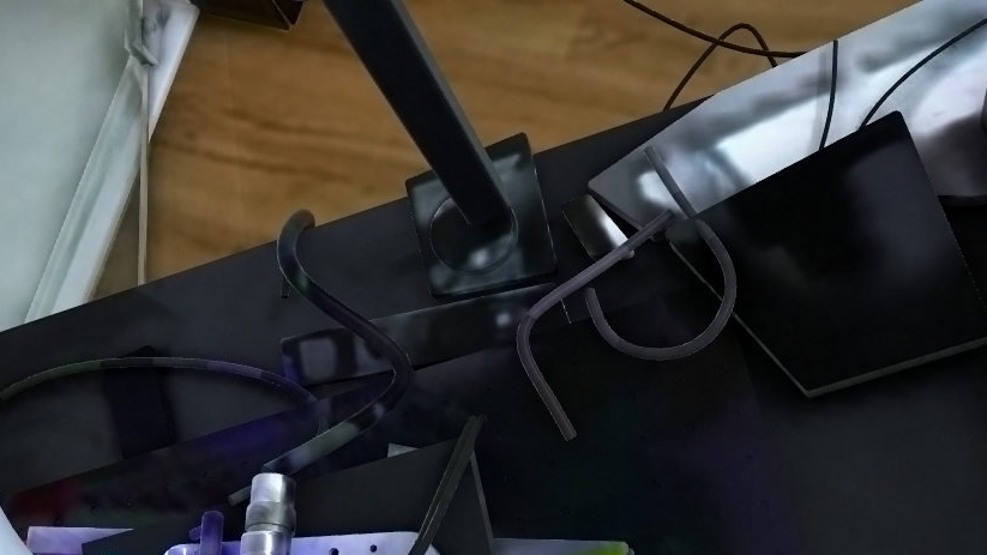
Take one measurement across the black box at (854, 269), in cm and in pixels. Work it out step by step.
True size ≈ 11.4 cm
Edge pixels: (743, 325), (948, 223)
Apparent size = √((948 − 743)² + (325 − 223)²) = 229 px
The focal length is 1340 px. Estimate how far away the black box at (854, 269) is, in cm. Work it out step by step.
Depth = focal length × true size ÷ apparent size = 1340 × 11.4 ÷ 229 = 66.7 cm
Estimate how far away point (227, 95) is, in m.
1.79
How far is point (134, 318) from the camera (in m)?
0.86
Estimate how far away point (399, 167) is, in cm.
169.2
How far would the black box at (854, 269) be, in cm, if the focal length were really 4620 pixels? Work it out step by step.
Depth = focal length × true size ÷ apparent size = 4620 × 11.4 ÷ 229 = 230.0 cm
